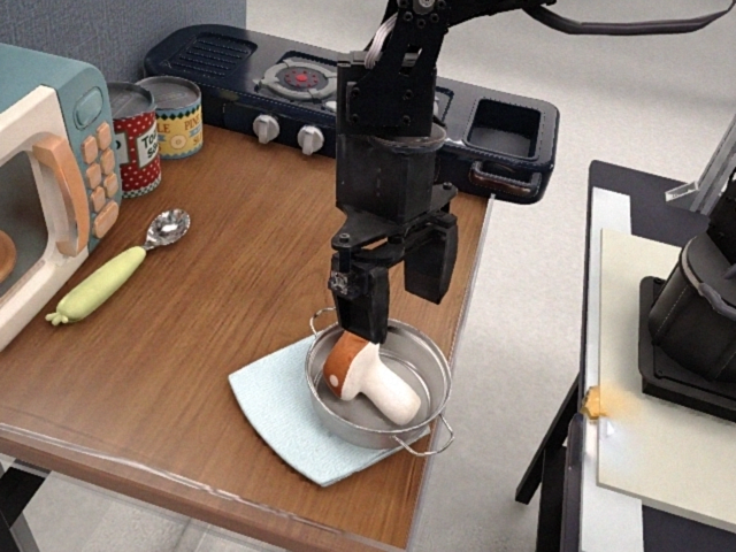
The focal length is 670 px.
**Question:** If you stretched a string from the green-handled utensil at (121,270) straight to the surface at (543,399), how long would it be? In millimeters, please.
**Answer:** 1055

**Question:** For the green-handled utensil at (121,270) and the surface at (354,120), whose distance to the camera is larger?
**Answer:** green-handled utensil at (121,270)

**Question:** Say which is nearer to the lens: the surface at (50,508) or the surface at (1,101).
**Answer:** surface at (1,101)

**Question:** The surface at (543,399) is how far from the camera? In millimeters, please.
**Answer:** 1385

